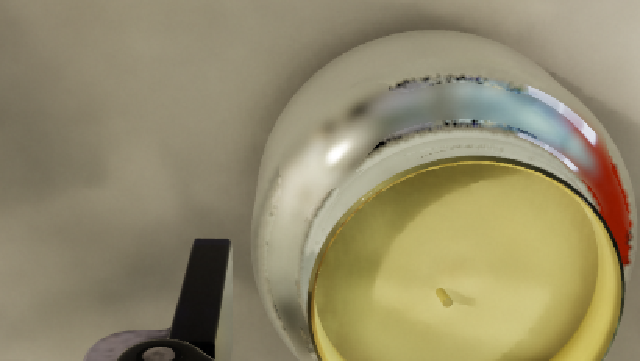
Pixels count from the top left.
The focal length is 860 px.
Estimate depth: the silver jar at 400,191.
Maybe 16.4 cm.
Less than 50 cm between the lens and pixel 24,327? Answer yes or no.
yes
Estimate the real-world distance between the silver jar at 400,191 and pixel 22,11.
My estimate is 9.8 cm.
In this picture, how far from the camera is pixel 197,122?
Depth: 20.7 cm.
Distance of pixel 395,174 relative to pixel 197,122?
I get 7.3 cm.
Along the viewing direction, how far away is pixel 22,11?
I'd say 19.7 cm.
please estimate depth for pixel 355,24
Somewhere near 20.0 cm.
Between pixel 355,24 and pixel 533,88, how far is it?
It's about 5.1 cm.
